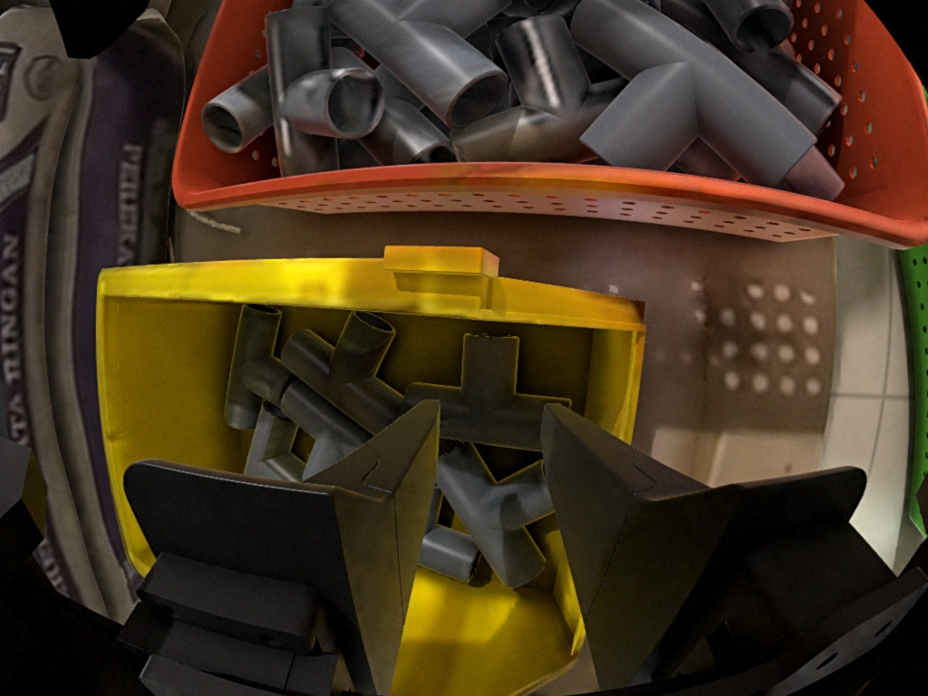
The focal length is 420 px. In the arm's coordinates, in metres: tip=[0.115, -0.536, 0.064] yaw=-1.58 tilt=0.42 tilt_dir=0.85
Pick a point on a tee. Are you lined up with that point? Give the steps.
Tee: pixel (293, 37)
Spot straight below the gripper: (527, 386)
Gap right in the picture ~ -0.072 m
Gap up in the picture ~ 0.124 m
Picture right, in the arm's axes = (cos(yaw), sin(yaw)) = (cos(-1.58), sin(-1.58)) = (-0.009, -1.000)
Picture up, in the arm's axes = (-sin(yaw), cos(yaw)) = (1.000, -0.009)
Move = gap right * picture right + gap up * picture up = -0.072 * (-0.009, -1.000) + 0.124 * (1.000, -0.009) = (0.125, 0.071) m
New position = tip + move = (0.115, -0.536) + (0.125, 0.071) = (0.240, -0.465) m
Length of the move = sqrt(0.125**2 + 0.071**2) = 0.144 m
Lined up (within 0.02 m)? 0.144 >= 0.02, so no
